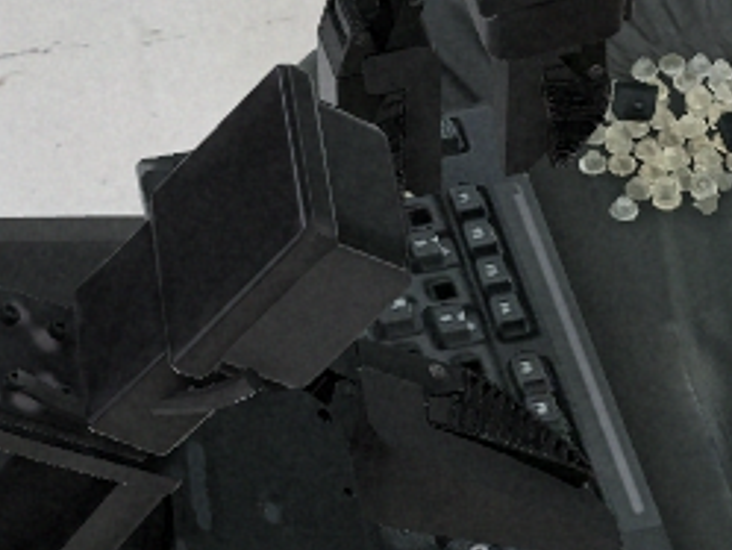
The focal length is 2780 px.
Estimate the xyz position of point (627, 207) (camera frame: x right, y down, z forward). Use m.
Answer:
(0.100, -0.026, 1.057)

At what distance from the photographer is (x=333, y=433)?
650 millimetres

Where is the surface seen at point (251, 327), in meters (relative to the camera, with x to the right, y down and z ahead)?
(-0.022, 0.010, 0.537)

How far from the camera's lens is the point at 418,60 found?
3.101ft

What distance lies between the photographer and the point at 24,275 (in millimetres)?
1282

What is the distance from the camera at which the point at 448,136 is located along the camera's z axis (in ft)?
3.49

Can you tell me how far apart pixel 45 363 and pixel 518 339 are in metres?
0.45

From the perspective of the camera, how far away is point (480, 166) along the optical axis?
3.481ft

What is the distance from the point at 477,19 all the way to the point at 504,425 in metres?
0.14

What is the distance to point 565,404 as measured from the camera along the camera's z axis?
981 mm

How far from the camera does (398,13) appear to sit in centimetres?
92.9

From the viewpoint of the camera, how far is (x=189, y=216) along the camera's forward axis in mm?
558

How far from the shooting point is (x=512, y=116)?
3.230ft

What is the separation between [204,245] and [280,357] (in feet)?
0.09

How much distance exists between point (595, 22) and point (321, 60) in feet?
0.61

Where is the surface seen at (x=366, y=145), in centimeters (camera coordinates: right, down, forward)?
(0.0, -2.6, 55.5)

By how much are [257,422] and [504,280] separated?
0.39m
